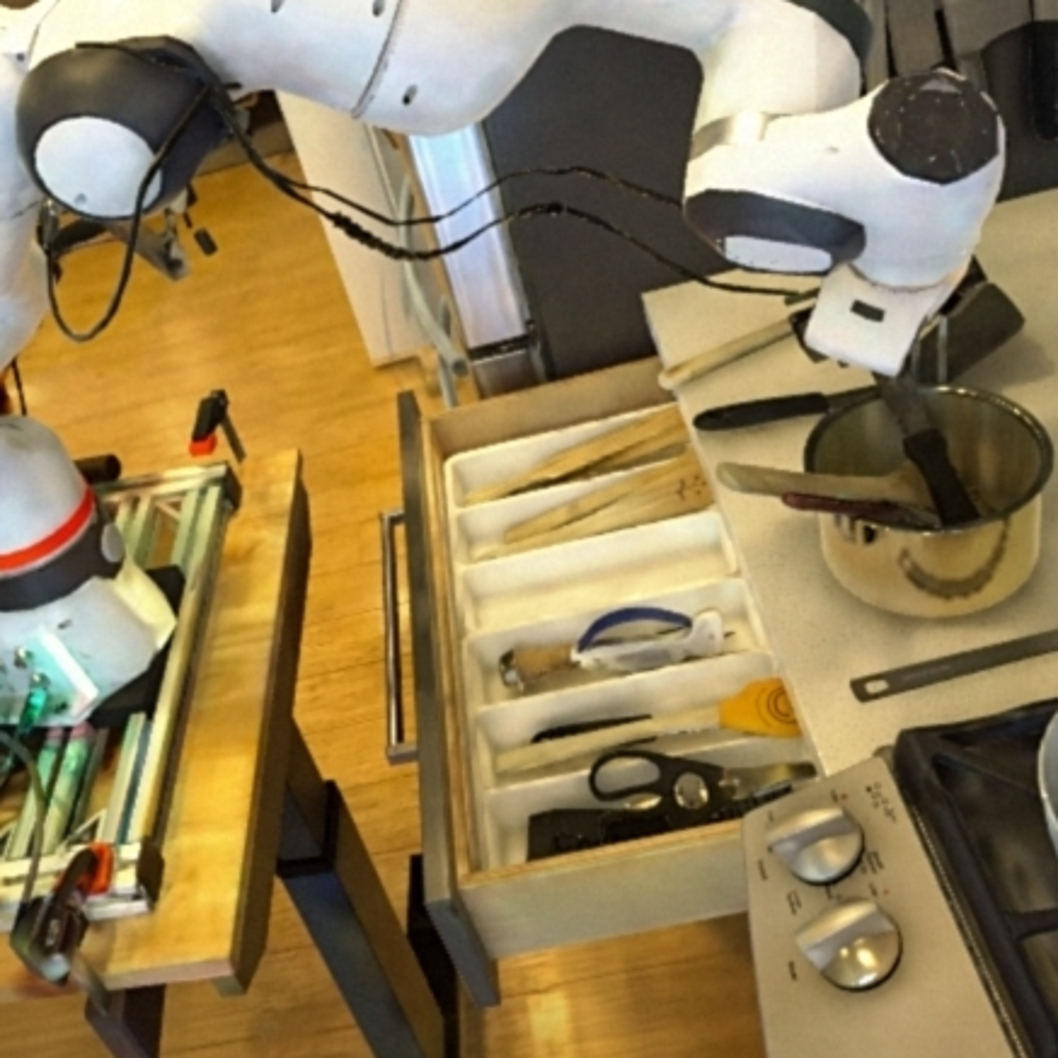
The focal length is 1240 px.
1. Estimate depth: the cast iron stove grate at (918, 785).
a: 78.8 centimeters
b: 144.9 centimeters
a
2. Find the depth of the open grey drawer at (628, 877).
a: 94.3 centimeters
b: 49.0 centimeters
a
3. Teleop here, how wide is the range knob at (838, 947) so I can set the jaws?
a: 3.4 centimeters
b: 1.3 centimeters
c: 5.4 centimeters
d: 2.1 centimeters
c
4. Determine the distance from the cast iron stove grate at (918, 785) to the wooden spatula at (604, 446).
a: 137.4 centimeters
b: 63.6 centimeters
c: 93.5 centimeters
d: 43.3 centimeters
b
